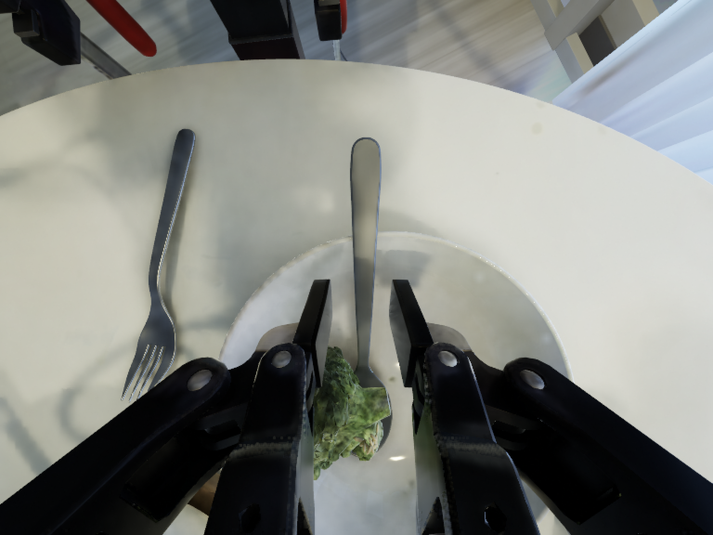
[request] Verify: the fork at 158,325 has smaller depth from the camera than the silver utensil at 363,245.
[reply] nope
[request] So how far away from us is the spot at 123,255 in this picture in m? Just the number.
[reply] 0.169
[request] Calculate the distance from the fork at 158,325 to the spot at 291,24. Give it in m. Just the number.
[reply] 0.362
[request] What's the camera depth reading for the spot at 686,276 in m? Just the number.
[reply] 0.161
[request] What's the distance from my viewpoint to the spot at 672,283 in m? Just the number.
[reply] 0.162
